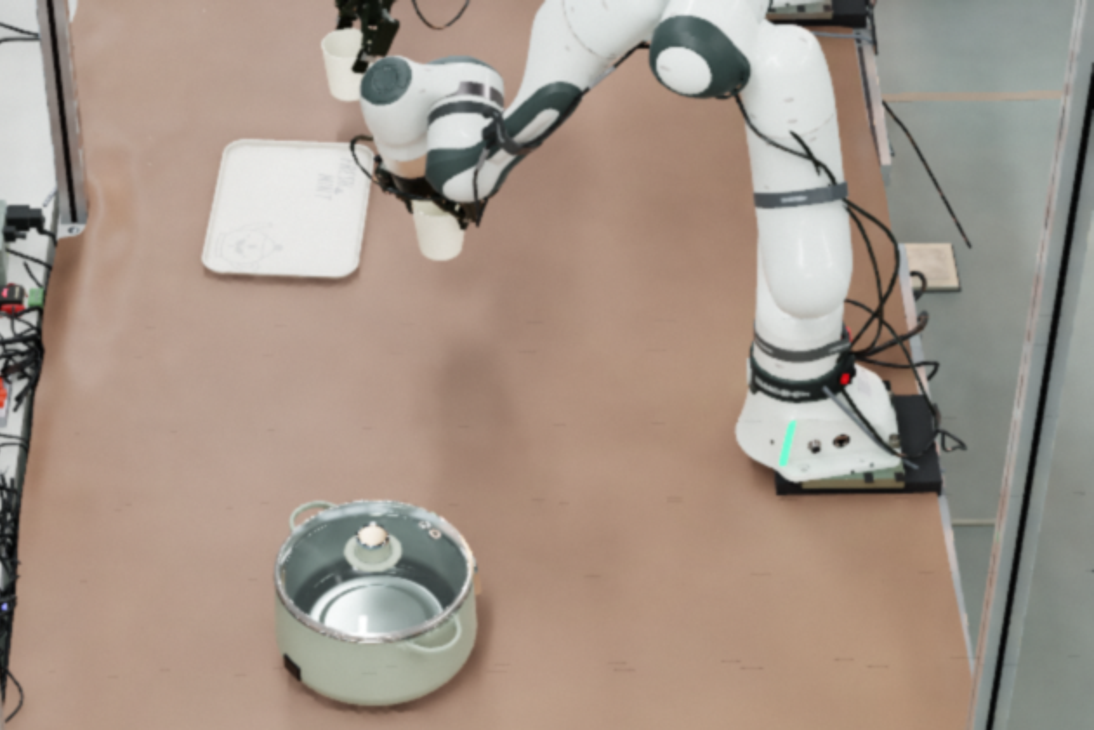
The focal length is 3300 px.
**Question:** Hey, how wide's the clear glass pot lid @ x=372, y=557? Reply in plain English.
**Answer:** Roughly 0.8 ft.

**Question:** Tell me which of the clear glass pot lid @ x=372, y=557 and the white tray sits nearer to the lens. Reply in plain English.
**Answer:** The clear glass pot lid is closest.

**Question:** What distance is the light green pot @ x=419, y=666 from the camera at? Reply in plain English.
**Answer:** 13.2 ft or so.

